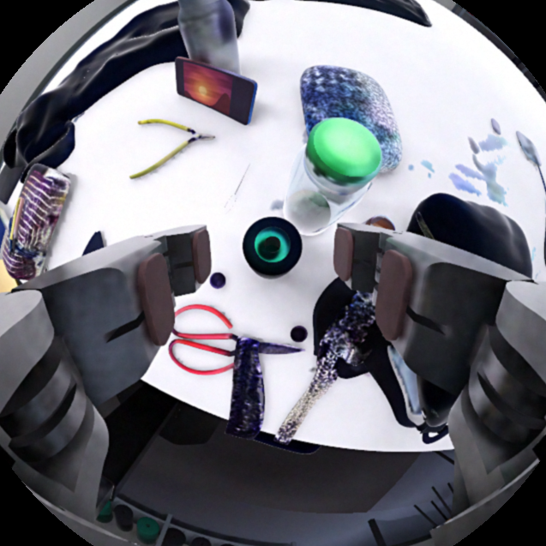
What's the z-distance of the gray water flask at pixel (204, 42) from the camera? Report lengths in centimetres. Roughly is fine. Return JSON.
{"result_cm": 17}
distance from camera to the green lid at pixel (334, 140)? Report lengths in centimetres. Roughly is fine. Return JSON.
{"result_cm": 12}
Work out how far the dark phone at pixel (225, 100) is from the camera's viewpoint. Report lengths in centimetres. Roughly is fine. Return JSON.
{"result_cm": 26}
